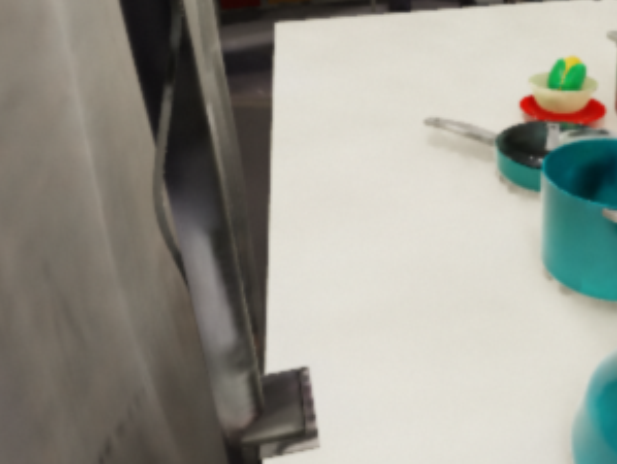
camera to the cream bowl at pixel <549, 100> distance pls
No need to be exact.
Along the camera's viewing axis, the cream bowl at pixel <549, 100> is 73 cm out.

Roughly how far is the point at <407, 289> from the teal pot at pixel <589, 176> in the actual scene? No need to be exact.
The real-world distance between the point at <407, 289> and the teal pot at pixel <589, 176> is approximately 18 cm.

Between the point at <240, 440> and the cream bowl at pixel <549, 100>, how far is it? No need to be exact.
Taking depth into account, the cream bowl at pixel <549, 100> and the point at <240, 440> are 52 cm apart.

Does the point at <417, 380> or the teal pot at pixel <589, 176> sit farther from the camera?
Of the point at <417, 380> and the teal pot at pixel <589, 176>, the one farther from the camera is the teal pot at pixel <589, 176>.

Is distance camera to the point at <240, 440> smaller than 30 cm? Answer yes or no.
no

